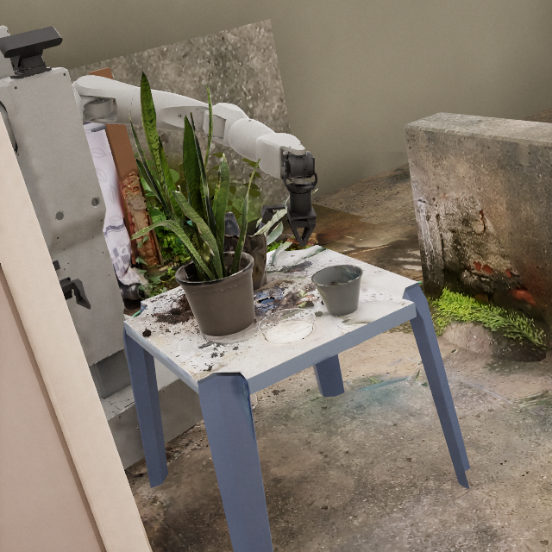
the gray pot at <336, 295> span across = 0.10 metres.
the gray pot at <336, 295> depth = 1.98 metres.
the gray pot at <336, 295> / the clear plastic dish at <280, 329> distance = 0.16 metres.
